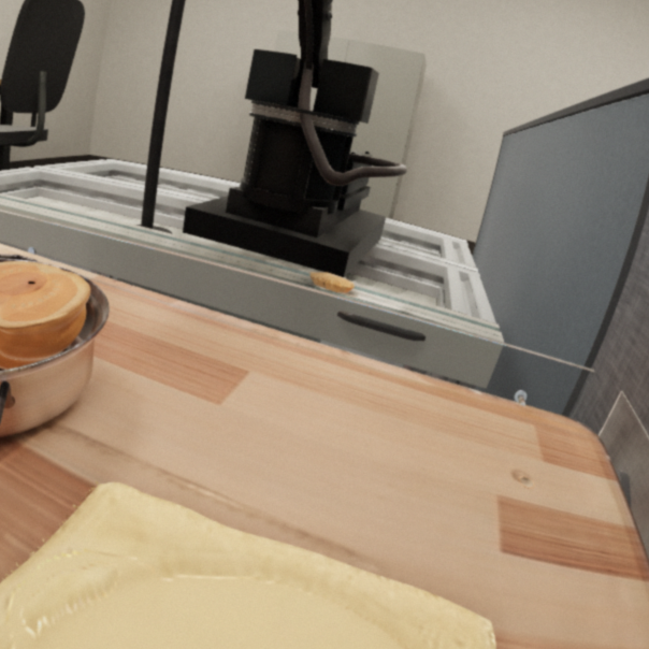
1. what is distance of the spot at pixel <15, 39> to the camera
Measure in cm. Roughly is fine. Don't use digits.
One hundred thirty-three centimetres
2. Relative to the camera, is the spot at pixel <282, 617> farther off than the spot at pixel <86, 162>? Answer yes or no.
No
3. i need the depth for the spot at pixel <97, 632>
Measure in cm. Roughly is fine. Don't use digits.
Eight centimetres
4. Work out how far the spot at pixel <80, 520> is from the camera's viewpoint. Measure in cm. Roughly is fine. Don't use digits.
Ten centimetres
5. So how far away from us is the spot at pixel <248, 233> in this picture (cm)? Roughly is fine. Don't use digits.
Thirty-nine centimetres
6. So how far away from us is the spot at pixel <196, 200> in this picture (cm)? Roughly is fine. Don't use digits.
Fifty-six centimetres
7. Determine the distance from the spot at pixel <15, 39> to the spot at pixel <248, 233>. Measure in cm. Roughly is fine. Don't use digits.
One hundred seventy-six centimetres
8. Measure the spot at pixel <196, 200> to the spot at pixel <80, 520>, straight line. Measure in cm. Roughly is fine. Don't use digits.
Fifty-one centimetres
